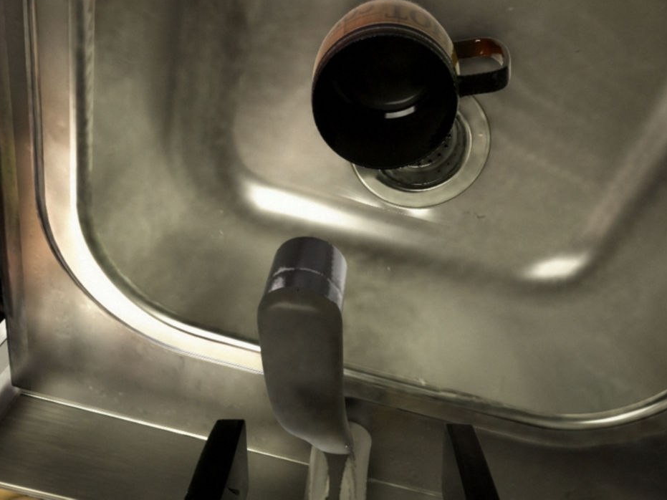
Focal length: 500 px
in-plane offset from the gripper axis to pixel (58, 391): 224 millimetres left / 137 millimetres down
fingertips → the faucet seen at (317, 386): 25 millimetres
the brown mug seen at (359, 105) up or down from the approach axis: up
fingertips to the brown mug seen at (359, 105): 301 millimetres
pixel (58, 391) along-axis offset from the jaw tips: 231 millimetres
